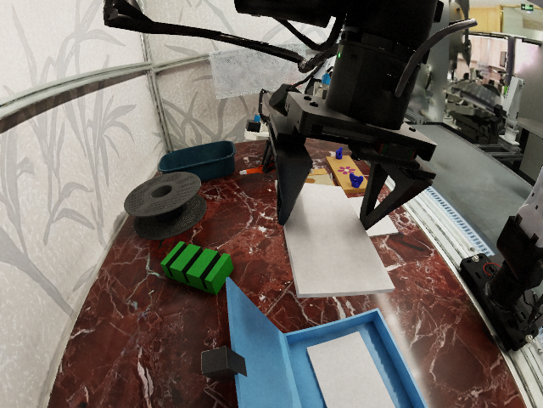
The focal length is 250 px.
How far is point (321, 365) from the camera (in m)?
0.273
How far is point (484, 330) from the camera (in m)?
0.262
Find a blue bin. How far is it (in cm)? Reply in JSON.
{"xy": [215, 157], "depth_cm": 84.2}
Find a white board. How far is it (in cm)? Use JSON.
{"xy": [323, 224], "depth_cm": 21.7}
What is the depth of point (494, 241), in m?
0.401
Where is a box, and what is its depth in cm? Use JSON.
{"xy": [263, 354], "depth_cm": 20.1}
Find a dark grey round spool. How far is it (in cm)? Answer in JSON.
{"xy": [175, 193], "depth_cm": 55.4}
